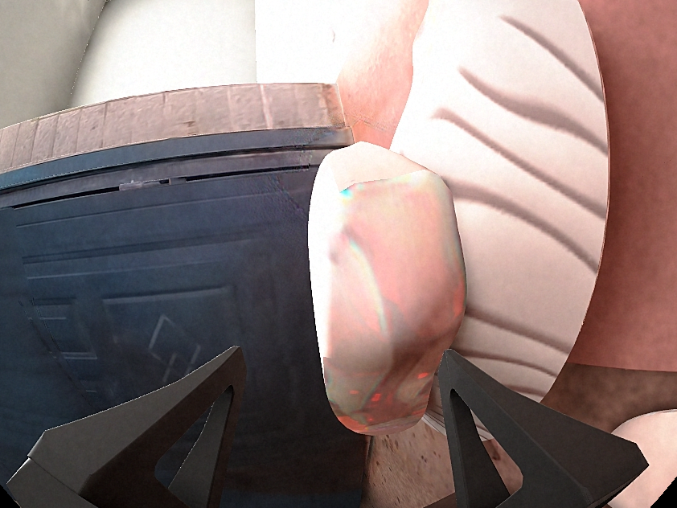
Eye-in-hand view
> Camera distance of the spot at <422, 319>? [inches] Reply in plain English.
Maybe 4.2 in.
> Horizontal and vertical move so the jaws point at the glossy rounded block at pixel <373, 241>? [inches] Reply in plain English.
0.5 in to the right and 1.3 in up to line up with the glossy rounded block at pixel <373, 241>.
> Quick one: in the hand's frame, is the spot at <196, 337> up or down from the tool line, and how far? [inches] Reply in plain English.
In the end effector's frame, the vertical correction needed to align with the spot at <196, 337> is 9.9 in down.
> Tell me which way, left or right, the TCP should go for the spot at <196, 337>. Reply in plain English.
My answer: left.
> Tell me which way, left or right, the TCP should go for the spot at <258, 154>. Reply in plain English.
Hmm, left.
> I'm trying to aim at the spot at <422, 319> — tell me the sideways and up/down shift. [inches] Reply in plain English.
1.2 in to the right and 0.4 in up to line up with the spot at <422, 319>.
